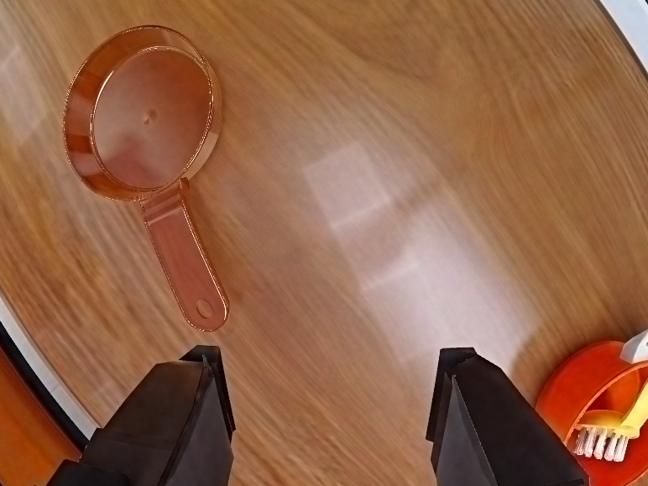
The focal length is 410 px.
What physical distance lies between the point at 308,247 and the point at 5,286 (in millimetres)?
202

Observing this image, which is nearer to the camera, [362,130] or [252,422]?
[362,130]

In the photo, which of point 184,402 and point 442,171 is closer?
point 184,402

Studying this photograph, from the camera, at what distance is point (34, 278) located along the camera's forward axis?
204mm

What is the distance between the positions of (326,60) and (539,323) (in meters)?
0.170

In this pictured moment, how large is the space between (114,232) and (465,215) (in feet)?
0.585

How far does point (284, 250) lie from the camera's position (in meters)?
0.192

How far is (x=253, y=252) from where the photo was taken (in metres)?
0.193

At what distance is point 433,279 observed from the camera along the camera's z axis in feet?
0.620

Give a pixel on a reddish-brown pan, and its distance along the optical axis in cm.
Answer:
[152, 128], 18.5 cm

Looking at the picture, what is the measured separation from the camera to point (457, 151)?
180mm

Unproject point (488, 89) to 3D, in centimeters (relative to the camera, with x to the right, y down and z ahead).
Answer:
(7.8, -7.5, 17.5)

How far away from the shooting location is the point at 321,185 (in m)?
0.187

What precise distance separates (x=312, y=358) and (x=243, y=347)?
0.116 ft

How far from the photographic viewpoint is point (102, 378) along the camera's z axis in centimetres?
20.9

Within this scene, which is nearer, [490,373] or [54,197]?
[490,373]

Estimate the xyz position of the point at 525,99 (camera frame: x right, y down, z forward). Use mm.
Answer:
(98, -71, 174)

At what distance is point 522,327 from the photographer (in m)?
0.189

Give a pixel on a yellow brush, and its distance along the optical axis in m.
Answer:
[616,421], 0.157 m
